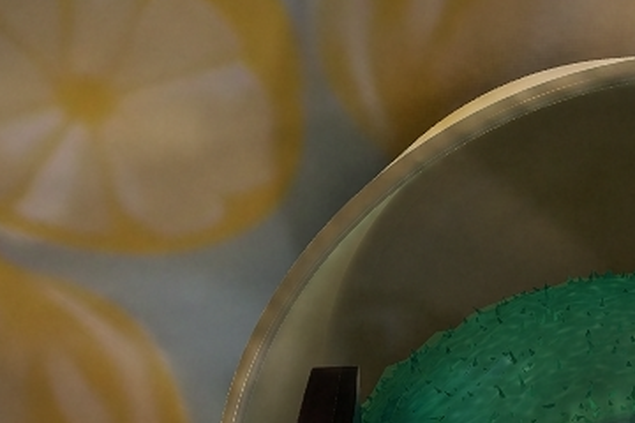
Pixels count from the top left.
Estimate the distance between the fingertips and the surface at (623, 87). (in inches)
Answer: 2.3 inches
